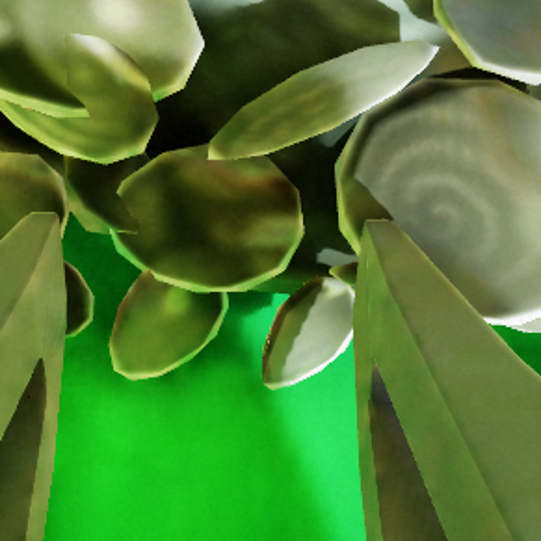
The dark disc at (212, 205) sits 12 cm from the camera.
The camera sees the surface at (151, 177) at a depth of 12 cm.
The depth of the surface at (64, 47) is 10 cm.
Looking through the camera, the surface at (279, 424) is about 15 cm away.
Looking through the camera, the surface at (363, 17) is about 11 cm away.
